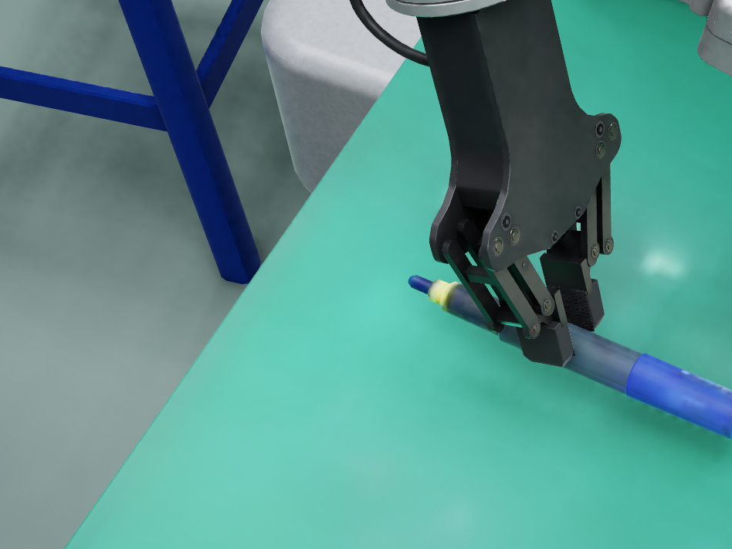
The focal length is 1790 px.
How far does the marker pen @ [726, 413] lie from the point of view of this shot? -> 63.7 cm.
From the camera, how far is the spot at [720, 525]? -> 66.3 cm.
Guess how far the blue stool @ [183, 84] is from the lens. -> 149.0 cm.
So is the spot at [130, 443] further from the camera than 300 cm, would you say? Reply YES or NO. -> NO.
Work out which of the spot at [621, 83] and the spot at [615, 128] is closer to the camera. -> The spot at [615, 128].
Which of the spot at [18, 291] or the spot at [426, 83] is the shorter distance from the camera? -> The spot at [426, 83].
